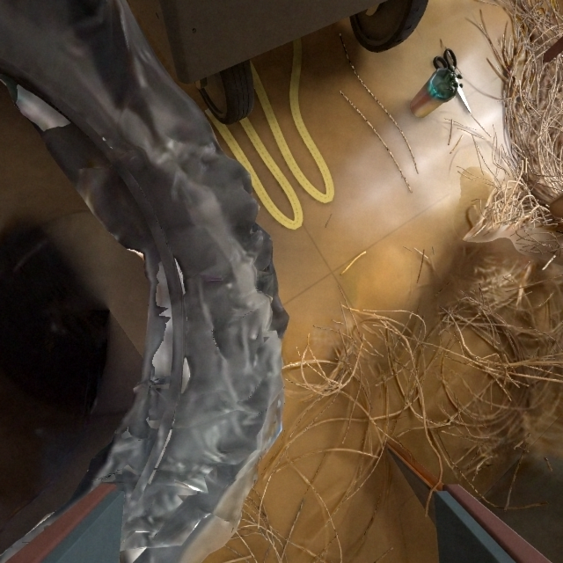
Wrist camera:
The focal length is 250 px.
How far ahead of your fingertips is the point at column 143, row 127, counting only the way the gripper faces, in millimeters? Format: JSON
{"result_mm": 52}

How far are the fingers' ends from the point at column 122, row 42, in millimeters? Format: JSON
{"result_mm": 232}

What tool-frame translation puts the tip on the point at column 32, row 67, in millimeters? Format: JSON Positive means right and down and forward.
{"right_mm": -145, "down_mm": -198, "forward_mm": 43}

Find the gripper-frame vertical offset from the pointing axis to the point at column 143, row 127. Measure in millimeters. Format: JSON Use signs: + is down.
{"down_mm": -166}

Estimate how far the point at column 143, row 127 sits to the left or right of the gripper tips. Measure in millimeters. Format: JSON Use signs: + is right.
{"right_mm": -82}

